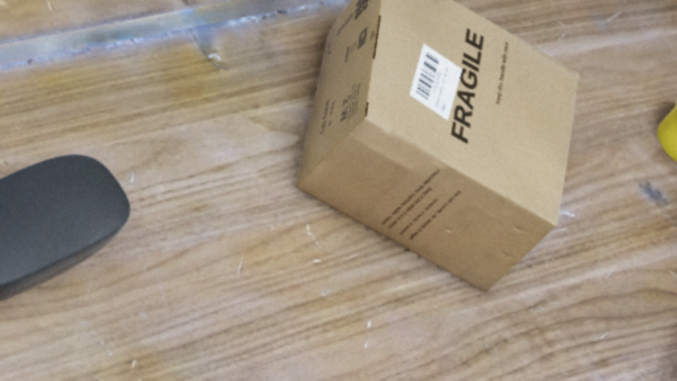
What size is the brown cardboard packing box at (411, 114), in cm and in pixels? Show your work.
Actual size: about 18.8 cm
Opposite edges: (322, 65), (561, 197)
Apparent size = sqrt((561 - 322)^2 + (197 - 65)^2) = 273 px
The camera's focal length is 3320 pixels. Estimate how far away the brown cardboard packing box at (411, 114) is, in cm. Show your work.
Depth = focal length * actual size / apparent size = 3320 * 18.8 / 273 = 228.6 cm
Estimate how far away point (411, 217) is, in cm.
218.7
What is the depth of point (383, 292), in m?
2.174
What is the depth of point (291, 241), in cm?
215.3
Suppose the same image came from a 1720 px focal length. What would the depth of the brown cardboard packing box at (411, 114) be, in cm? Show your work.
Depth = focal length * actual size / apparent size = 1720 * 18.8 / 273 = 118.4 cm
